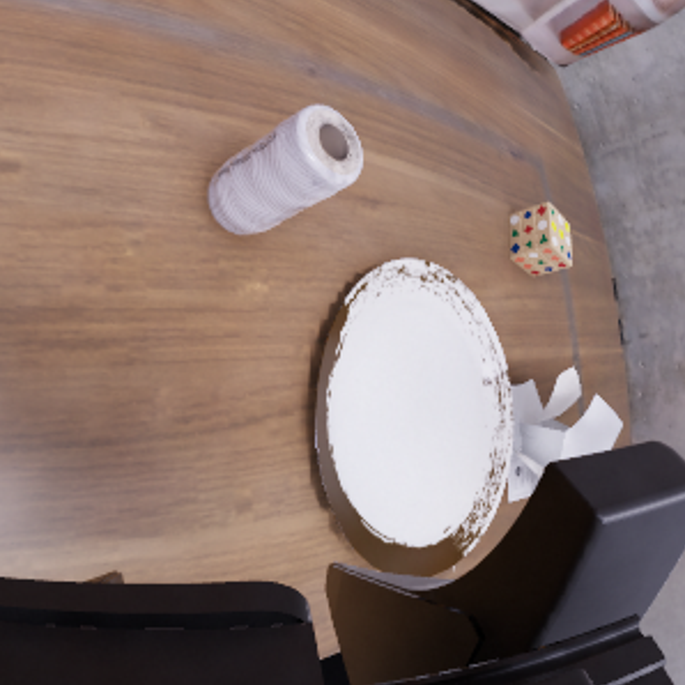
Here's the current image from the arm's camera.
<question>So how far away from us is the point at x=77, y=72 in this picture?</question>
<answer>approx. 28.9 cm</answer>
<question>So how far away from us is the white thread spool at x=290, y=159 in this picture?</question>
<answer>approx. 28.0 cm</answer>
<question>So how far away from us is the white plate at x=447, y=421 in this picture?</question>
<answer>approx. 48.3 cm</answer>
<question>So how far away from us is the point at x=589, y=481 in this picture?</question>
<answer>approx. 5.4 cm</answer>
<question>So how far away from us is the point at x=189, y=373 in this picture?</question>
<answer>approx. 31.9 cm</answer>
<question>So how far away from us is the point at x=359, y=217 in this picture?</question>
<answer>approx. 44.4 cm</answer>
